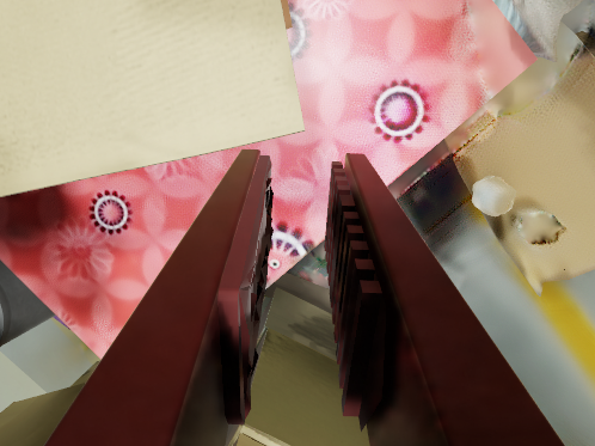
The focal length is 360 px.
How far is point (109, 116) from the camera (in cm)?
14.5
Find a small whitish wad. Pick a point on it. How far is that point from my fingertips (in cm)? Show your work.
Where the fingertips would meet: at (300, 202), depth ≈ 7.8 cm
Small whitish wad: at (495, 189), depth ≈ 45.4 cm
Ahead = object depth - fingertip depth = 45.4 - 7.8 = 37.6 cm
Right of the fingertips ≈ 25.1 cm
Down from the fingertips ≈ -3.3 cm
Straight-line distance = √(ahead² + right² + down²) = √(37.6² + 25.1² + (-3.3)²) = 45.3 cm
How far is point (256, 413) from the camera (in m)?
0.51
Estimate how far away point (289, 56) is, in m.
0.14
